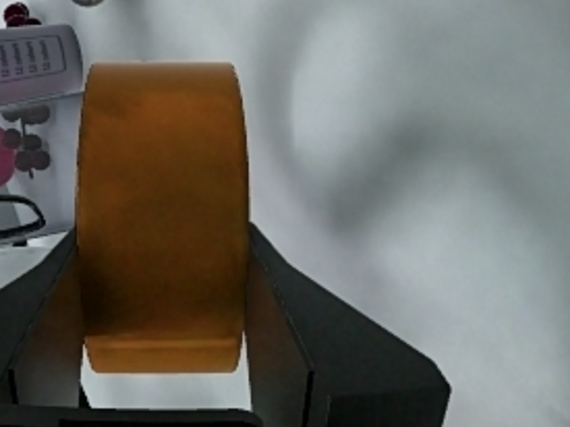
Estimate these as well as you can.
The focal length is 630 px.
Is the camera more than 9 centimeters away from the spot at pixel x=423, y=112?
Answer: Yes.
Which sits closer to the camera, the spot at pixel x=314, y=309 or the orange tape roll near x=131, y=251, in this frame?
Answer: Of the spot at pixel x=314, y=309 and the orange tape roll near x=131, y=251, nearest the camera position is the spot at pixel x=314, y=309.
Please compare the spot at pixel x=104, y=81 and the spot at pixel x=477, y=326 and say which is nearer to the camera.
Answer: In the comparison between the spot at pixel x=104, y=81 and the spot at pixel x=477, y=326, the closer to the camera is the spot at pixel x=104, y=81.
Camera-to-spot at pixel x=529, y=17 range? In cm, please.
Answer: Measured from the camera, the spot at pixel x=529, y=17 is 15.2 centimeters away.
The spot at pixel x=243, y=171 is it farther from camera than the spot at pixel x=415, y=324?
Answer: No.
